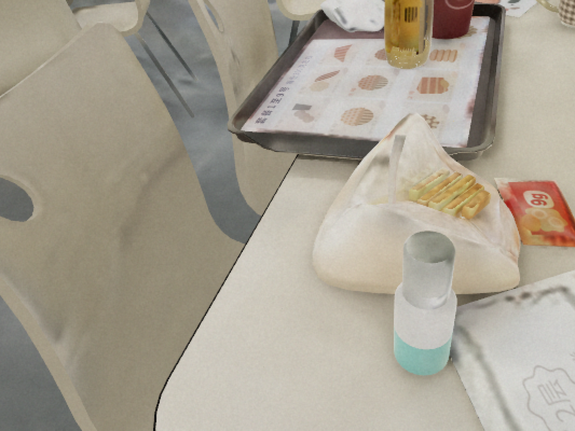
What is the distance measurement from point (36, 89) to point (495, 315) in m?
0.506

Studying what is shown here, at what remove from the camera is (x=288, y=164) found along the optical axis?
108.3 centimetres

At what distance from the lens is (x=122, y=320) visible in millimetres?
643

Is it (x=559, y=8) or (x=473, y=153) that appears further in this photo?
(x=559, y=8)

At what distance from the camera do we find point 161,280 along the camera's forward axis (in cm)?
73.6

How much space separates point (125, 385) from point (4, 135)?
0.356 meters

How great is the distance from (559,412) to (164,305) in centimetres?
57.6

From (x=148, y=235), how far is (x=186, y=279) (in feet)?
0.431

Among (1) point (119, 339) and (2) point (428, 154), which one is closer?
(2) point (428, 154)

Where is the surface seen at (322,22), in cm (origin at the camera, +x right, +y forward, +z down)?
(5.8, 81.1, -32.7)

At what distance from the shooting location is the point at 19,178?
489 mm

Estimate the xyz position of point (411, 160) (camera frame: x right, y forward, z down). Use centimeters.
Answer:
(10.8, 41.8, -4.8)

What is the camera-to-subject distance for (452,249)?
0.260m

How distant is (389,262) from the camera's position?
35.0 centimetres

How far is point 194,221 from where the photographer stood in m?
0.807

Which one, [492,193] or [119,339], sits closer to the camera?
[492,193]

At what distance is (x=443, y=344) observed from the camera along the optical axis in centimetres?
29.9
